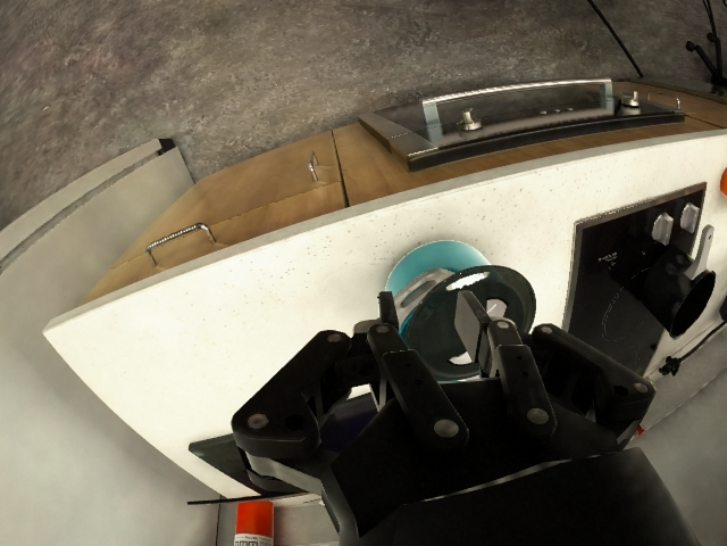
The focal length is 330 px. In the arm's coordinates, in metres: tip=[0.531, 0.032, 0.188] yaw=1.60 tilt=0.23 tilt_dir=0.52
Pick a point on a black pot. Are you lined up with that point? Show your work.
Black pot: at (673, 294)
Where the gripper would land: (383, 215)
Gap right in the picture ≈ 0.397 m
Gap up in the picture ≈ -0.079 m
Picture right, in the arm's axes = (cos(yaw), sin(yaw)) = (cos(1.60), sin(1.60)) = (-0.029, 1.000)
Picture up, in the arm's axes = (-sin(yaw), cos(yaw)) = (-1.000, -0.029)
Move = gap right * picture right + gap up * picture up = 0.397 * (-0.029, 1.000) + (-0.079) * (-1.000, -0.029) = (0.067, 0.399) m
Target = tip + move = (0.531, 0.032) + (0.067, 0.399) = (0.598, 0.431) m
Length of the move = sqrt(0.067^2 + 0.399^2) = 0.405 m
Lined up (within 0.02 m)? 0.405 >= 0.02, so no
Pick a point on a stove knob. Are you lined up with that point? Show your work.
Stove knob: at (665, 223)
Where the gripper would land: (383, 215)
Gap right in the picture ≈ 0.377 m
Gap up in the picture ≈ 0.003 m
Picture right, in the arm's axes = (cos(yaw), sin(yaw)) = (cos(1.60), sin(1.60)) = (-0.029, 1.000)
Picture up, in the arm's axes = (-sin(yaw), cos(yaw)) = (-1.000, -0.029)
Move = gap right * picture right + gap up * picture up = 0.377 * (-0.029, 1.000) + 0.003 * (-1.000, -0.029) = (-0.014, 0.377) m
Target = tip + move = (0.531, 0.032) + (-0.014, 0.377) = (0.517, 0.409) m
Length of the move = sqrt((-0.014)^2 + 0.377^2) = 0.377 m
Lined up (within 0.02 m)? 0.377 >= 0.02, so no
